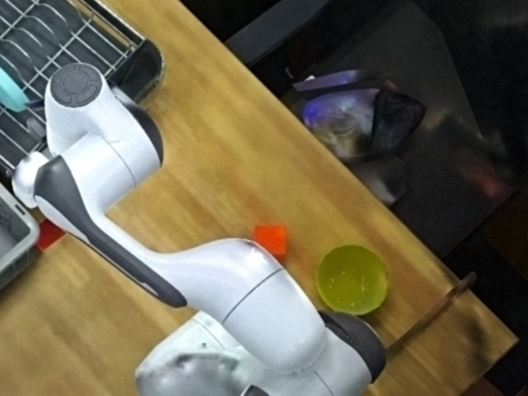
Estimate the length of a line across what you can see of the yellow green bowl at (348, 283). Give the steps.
Real size ≈ 12.1 cm
Opposite edges: (316, 271), (389, 287)
Size in pixels = √((389 - 316)² + (287 - 271)²) = 75 px
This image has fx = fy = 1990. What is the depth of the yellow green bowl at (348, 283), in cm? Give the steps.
Depth = focal length × real size / size in pixels = 1990 × 12.1 / 75 = 321.1 cm
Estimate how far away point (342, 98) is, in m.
3.607
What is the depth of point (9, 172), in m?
3.301
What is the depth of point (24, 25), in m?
3.402
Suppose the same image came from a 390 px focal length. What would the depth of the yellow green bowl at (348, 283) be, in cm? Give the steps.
Depth = focal length × real size / size in pixels = 390 × 12.1 / 75 = 62.9 cm
